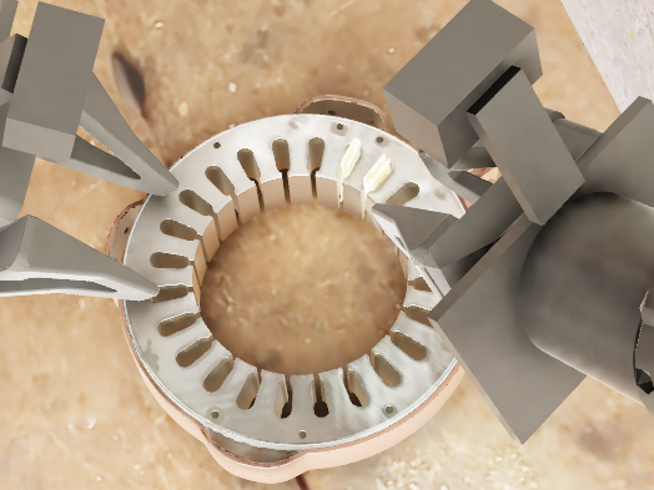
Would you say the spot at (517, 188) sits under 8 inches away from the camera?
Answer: no
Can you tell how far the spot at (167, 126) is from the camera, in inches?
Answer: 28.1 inches
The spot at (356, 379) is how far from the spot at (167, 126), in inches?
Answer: 5.9 inches
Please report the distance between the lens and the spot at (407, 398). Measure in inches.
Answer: 24.8 inches
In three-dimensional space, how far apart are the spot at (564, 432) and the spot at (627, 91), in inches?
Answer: 12.8 inches
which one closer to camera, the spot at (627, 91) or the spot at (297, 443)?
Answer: the spot at (297, 443)
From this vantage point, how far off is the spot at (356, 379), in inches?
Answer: 25.2 inches
